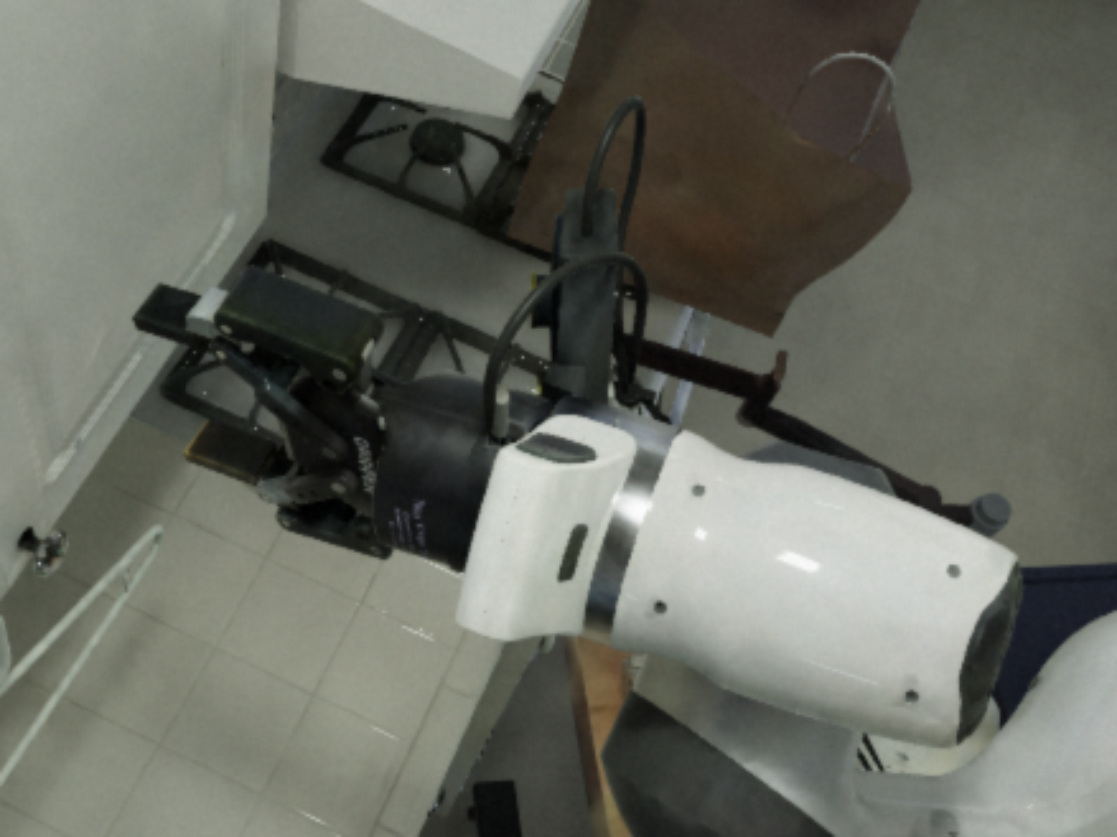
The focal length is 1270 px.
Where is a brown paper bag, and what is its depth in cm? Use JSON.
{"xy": [790, 184], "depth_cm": 133.8}
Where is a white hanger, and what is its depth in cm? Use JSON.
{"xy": [141, 543], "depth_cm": 99.9}
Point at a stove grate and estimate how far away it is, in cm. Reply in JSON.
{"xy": [393, 359], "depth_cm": 150.6}
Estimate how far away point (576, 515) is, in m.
0.43
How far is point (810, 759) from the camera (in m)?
0.51
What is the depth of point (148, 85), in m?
0.68
